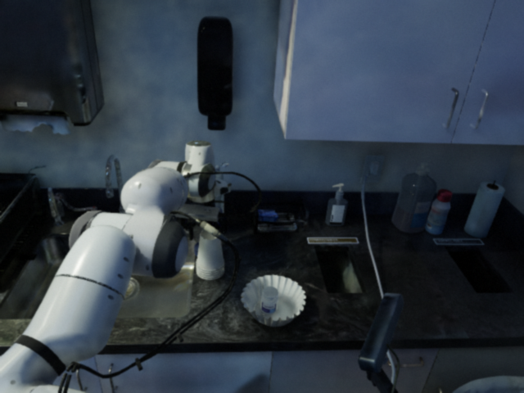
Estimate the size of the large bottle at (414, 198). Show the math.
Actual size ≈ 22.0 cm
Opposite edges: (406, 232), (421, 176)
Size in pixels = sqrt((421 - 406)^2 + (232 - 176)^2) = 58 px
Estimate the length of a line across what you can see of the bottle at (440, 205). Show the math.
Actual size ≈ 17.7 cm
Opposite edges: (432, 234), (446, 189)
Size in pixels = sqrt((446 - 432)^2 + (234 - 189)^2) = 47 px
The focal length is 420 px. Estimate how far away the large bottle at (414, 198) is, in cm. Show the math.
Distance = focal length * actual size / size in pixels = 420 * 22.0 / 58 = 159.3 cm
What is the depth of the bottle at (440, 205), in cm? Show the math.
Distance = focal length * actual size / size in pixels = 420 * 17.7 / 47 = 158.2 cm
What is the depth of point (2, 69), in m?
1.10
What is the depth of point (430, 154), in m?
1.57
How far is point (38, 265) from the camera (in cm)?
140.1
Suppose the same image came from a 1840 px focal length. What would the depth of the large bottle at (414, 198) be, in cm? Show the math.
Distance = focal length * actual size / size in pixels = 1840 * 22.0 / 58 = 697.9 cm
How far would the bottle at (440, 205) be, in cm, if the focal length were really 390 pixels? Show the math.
Distance = focal length * actual size / size in pixels = 390 * 17.7 / 47 = 146.9 cm
